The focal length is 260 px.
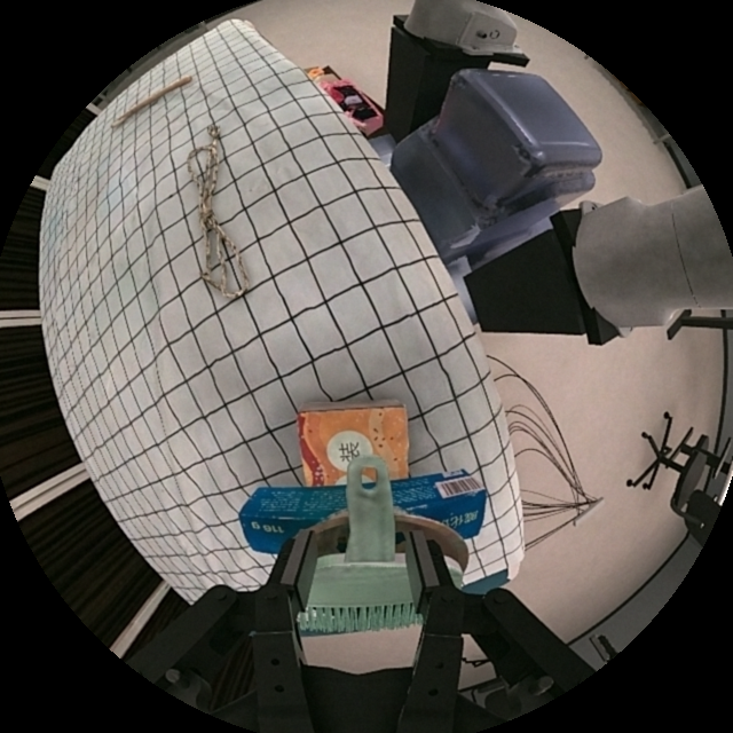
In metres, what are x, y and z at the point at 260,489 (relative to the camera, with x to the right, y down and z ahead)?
(-0.100, 0.117, 0.217)

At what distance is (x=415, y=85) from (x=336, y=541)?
68.4 cm

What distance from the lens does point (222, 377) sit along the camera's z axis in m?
0.26

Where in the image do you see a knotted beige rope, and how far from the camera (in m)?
(204, 206), 0.227 m

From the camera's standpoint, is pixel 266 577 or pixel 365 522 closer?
pixel 365 522

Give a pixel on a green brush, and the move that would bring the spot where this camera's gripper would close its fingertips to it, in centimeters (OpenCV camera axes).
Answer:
(343, 577), offset (-1.1, 3.7, 1.6)

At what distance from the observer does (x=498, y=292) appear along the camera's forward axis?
0.43m

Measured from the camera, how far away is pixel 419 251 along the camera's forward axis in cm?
25.7

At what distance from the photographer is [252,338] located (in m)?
0.26

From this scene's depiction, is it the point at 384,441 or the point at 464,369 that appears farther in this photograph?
the point at 464,369

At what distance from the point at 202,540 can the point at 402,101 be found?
0.91 m

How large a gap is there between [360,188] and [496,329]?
0.40 m

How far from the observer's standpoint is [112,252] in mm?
239

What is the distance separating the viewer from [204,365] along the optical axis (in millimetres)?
261

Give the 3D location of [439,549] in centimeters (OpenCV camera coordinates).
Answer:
(3.2, 8.1, 9.5)

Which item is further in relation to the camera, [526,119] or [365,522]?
[526,119]

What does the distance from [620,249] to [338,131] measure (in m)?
0.34

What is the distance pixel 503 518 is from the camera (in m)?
0.28

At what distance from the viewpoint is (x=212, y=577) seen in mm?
313
